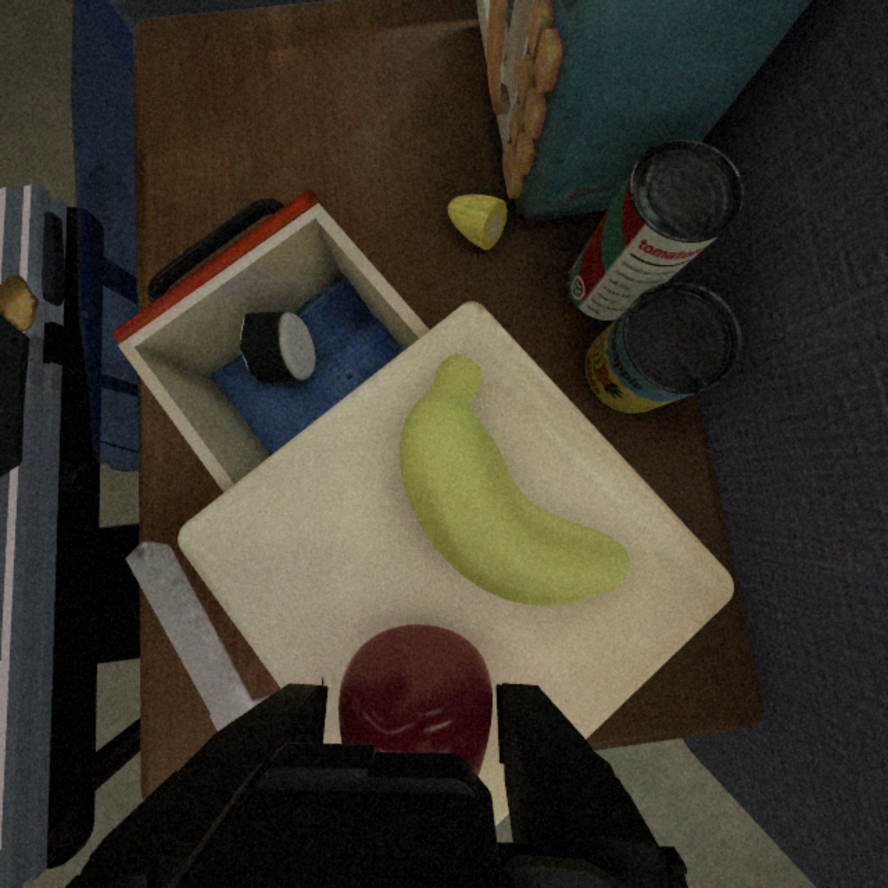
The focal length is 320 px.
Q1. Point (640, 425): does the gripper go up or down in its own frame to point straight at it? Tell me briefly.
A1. Move up.

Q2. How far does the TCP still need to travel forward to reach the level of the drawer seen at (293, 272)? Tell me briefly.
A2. About 50 mm, forward only.

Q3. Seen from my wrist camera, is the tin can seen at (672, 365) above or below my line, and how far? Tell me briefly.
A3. 134 mm up relative to the gripper axis.

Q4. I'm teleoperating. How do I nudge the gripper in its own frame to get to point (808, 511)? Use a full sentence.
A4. Travel 207 mm to the right, 52 mm up and 73 mm forward.

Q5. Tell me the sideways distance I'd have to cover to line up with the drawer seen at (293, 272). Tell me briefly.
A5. About 69 mm to the left, I think.

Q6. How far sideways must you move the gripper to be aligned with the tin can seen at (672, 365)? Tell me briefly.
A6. 138 mm to the right or so.

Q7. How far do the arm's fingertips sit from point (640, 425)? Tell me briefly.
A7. My estimate: 219 mm.

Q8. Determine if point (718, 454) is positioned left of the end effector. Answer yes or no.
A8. no

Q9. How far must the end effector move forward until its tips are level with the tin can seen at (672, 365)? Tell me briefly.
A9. Approximately 71 mm.

